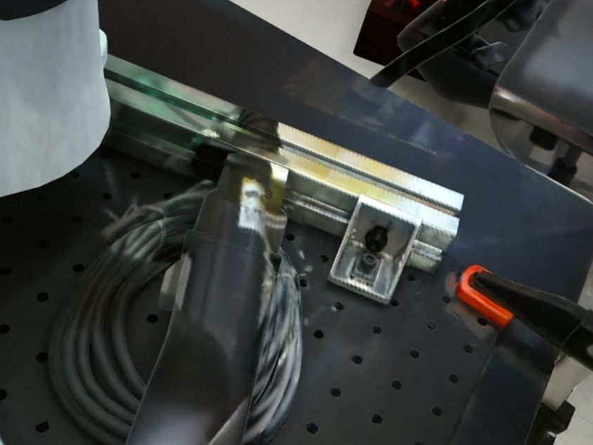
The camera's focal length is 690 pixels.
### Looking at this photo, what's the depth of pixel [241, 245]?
34.8 cm or so.

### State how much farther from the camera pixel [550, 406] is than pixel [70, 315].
Approximately 9.9 cm.

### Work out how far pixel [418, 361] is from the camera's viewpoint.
It's 39.0 cm away.

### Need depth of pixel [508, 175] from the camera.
Somewhere near 55.1 cm.

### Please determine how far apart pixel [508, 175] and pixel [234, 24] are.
Around 26.5 cm, point to point.

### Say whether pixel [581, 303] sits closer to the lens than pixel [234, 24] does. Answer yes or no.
no

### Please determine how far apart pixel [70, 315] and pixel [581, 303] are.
Around 147.1 cm, point to point.

